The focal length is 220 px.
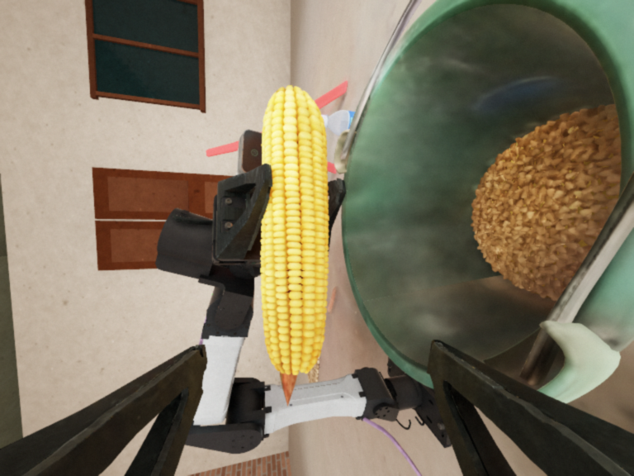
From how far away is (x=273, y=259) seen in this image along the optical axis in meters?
0.137

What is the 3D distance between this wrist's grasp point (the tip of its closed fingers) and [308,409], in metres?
0.420

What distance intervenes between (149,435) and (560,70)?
0.358 meters

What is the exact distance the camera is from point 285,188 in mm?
138

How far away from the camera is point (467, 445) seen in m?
0.067

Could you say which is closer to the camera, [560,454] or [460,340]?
[560,454]

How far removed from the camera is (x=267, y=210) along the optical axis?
14.4 centimetres

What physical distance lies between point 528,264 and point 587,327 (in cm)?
26.6

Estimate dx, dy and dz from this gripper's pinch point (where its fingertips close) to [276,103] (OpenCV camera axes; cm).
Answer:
(-2.8, -14.0, 6.3)

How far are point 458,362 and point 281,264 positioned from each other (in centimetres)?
9.4

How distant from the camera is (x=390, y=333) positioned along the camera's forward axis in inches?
9.91

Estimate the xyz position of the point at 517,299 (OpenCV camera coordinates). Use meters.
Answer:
(0.267, 0.082, 0.293)

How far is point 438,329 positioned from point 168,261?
319mm

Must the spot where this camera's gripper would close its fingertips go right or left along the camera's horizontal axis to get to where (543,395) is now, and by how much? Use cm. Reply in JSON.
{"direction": "right", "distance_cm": 5.4}

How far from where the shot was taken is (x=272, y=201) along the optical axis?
5.49 inches

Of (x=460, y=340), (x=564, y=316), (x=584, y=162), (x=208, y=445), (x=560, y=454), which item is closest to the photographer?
(x=560, y=454)

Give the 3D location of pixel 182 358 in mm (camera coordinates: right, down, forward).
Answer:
(-47, 42, 77)

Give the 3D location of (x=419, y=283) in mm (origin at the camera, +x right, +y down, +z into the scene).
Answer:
(152, 67, 326)

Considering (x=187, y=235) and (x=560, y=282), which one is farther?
(x=560, y=282)

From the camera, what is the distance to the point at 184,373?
74 millimetres

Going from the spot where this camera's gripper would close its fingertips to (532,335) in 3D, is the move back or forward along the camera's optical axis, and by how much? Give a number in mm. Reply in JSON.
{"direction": "forward", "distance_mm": 19}

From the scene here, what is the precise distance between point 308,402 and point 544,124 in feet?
1.869

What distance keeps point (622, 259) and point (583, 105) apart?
291 mm

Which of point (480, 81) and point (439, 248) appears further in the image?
point (439, 248)

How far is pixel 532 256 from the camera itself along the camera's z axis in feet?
0.942

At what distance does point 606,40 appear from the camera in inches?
3.39

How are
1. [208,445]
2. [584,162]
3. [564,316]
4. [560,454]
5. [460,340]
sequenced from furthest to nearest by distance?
[208,445], [584,162], [460,340], [564,316], [560,454]
